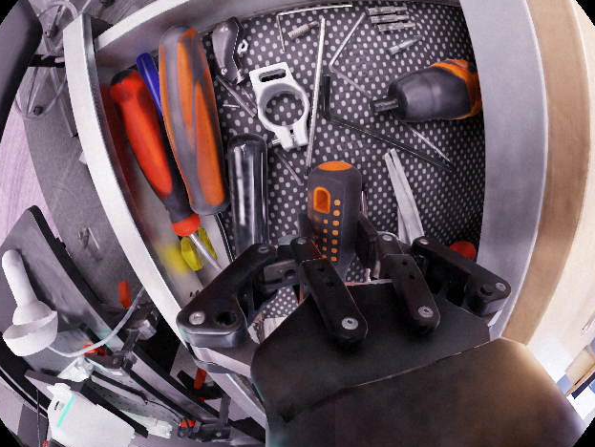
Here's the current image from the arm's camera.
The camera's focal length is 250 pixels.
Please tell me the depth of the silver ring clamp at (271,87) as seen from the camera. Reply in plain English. Looking through the camera, the silver ring clamp at (271,87) is about 12 centimeters away.
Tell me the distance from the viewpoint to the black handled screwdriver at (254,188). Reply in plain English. Along the camera's viewing axis, the black handled screwdriver at (254,188) is 14 centimeters out.
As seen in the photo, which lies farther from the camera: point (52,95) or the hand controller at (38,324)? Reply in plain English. As for point (52,95) and the hand controller at (38,324), the farther away is point (52,95).
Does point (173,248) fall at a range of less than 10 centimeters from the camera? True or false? False.
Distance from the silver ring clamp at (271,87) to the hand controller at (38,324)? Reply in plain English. distance from the hand controller at (38,324) to the silver ring clamp at (271,87) is roughly 43 centimeters
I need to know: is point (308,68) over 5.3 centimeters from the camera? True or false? True.
